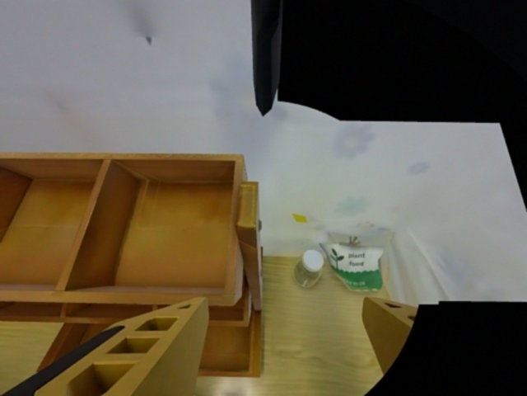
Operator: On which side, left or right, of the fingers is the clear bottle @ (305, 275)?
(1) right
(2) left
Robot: 1
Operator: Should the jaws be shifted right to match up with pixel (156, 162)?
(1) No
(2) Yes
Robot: 1
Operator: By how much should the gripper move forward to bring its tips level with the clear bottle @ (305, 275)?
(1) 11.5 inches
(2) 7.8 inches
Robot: 1
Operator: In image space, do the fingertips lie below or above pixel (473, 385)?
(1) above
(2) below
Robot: 1
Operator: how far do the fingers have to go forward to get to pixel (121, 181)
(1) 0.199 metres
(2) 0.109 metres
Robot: 2
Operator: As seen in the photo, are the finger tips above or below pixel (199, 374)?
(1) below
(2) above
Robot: 2
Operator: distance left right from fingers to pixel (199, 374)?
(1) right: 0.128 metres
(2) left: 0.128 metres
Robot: 2
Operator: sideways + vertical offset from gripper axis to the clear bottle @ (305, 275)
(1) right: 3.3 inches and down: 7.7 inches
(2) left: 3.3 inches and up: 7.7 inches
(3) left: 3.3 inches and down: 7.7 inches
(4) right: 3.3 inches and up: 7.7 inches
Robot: 1
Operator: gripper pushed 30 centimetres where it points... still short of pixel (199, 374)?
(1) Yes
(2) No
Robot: 2
